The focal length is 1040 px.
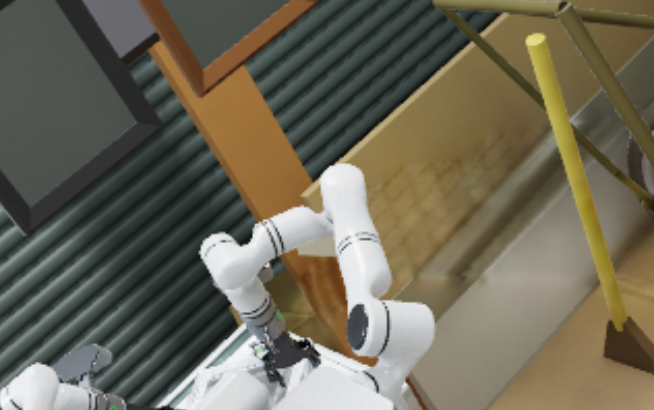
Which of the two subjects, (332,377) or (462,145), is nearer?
(332,377)

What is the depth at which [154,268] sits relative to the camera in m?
3.704

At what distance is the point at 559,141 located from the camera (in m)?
2.501

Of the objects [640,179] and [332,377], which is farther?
[640,179]

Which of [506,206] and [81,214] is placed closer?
[506,206]

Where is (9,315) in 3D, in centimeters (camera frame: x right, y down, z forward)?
(-103.5, 36.3, 344.3)

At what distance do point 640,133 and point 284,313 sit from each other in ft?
3.892

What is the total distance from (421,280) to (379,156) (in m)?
0.405

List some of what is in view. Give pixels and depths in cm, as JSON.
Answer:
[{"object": "long yellow pole", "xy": [623, 336], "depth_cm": 297.4}]

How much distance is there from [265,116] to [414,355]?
1306 millimetres

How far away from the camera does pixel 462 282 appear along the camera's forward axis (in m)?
3.096

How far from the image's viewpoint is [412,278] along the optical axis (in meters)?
2.978

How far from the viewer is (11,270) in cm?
340.2

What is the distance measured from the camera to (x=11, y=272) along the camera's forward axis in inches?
133.97

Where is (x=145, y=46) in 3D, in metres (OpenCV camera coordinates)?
(-0.358, -0.313, 2.105)

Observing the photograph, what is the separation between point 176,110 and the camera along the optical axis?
144.01 inches

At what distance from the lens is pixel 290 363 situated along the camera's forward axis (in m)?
1.784

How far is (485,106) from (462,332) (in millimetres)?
680
